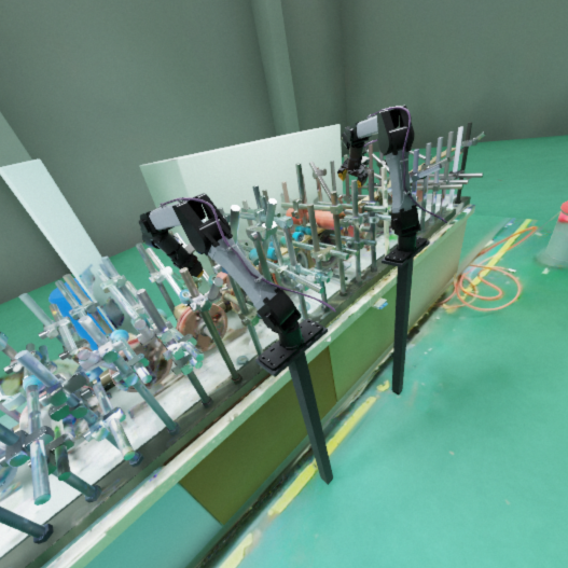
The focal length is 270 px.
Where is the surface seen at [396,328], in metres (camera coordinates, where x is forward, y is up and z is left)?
(1.256, -0.210, -0.524)

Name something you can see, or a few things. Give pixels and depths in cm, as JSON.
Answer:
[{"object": "grey metal cylinder", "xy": [282, 269], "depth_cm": 103.2}]

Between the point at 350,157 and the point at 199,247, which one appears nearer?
the point at 199,247

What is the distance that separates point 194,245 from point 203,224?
0.057 meters

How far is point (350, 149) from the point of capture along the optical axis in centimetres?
120.6

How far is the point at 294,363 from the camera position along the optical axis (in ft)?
2.457

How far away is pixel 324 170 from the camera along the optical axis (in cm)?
156.4

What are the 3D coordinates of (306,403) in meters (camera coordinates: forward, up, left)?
(0.844, -0.389, -0.073)

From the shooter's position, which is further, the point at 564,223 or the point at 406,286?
the point at 564,223

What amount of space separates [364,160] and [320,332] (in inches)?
35.92

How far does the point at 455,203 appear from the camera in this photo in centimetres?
198.4

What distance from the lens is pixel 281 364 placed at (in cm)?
68.4

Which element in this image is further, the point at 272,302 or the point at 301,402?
the point at 301,402

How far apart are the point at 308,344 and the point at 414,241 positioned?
59.1cm

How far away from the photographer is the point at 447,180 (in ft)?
5.521

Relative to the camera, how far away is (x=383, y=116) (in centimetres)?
92.0

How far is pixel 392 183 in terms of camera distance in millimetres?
989

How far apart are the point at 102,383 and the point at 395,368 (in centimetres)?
134.5
